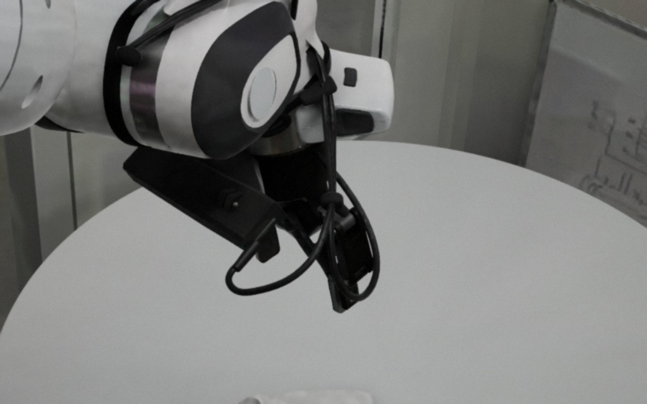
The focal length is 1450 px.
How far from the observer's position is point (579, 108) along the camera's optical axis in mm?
2719

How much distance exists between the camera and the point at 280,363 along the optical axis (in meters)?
1.663

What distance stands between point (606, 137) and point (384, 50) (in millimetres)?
448

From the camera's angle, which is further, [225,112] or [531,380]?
[531,380]

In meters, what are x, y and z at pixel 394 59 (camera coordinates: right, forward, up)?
(0.131, 2.665, 0.264)

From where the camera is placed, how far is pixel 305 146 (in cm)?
102.3

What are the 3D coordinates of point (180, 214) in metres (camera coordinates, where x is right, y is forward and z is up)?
(-0.185, 1.866, -0.016)

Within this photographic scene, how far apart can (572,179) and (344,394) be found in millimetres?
1326

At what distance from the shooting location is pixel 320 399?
5.013 ft

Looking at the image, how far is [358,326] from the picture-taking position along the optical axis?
1.717 meters

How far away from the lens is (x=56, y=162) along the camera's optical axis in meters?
2.129

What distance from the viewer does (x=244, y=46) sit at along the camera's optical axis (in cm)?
88.5

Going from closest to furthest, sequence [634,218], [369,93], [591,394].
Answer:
[369,93]
[591,394]
[634,218]

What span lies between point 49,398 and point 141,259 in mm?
252

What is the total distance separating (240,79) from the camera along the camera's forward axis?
88.0 cm

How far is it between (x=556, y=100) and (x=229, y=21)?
6.313ft

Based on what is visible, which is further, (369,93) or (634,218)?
(634,218)

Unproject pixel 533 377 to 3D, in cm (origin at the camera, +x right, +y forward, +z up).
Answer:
(24.2, 166.4, -20.2)

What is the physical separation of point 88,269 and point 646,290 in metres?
0.689

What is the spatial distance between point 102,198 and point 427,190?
1.891ft

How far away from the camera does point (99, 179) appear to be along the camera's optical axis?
2.219 m

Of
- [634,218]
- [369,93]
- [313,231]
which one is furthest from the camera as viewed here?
[634,218]
